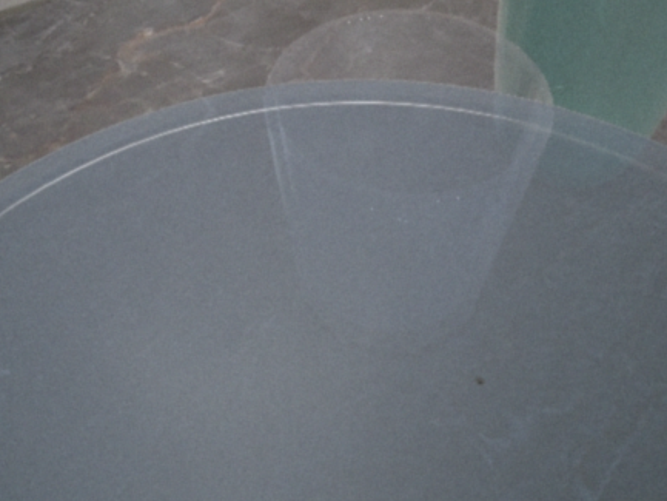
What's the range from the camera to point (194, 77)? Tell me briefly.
Approximately 404 millimeters.
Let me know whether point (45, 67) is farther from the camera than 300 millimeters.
Yes
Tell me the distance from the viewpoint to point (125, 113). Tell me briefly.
389 millimeters, roughly.
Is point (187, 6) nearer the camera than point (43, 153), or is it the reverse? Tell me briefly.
Point (43, 153).
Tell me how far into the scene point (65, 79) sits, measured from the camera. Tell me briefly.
The camera is 402 millimeters from point (65, 79).
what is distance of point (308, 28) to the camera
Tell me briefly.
Somewhere near 428 millimeters.
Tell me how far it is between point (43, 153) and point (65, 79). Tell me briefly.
It's about 48 millimeters.
